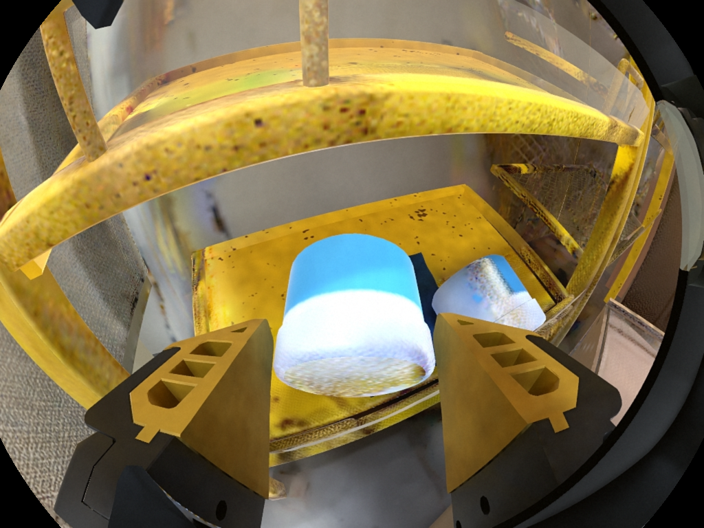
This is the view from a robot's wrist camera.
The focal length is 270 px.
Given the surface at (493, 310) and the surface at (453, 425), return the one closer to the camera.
surface at (453, 425)

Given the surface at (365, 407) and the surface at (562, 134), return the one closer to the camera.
surface at (562, 134)

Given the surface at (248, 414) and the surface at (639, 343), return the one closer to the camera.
surface at (248, 414)

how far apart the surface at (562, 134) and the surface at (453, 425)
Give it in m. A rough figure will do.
0.10

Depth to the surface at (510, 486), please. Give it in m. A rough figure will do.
0.03

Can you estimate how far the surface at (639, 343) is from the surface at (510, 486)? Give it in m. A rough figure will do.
0.19

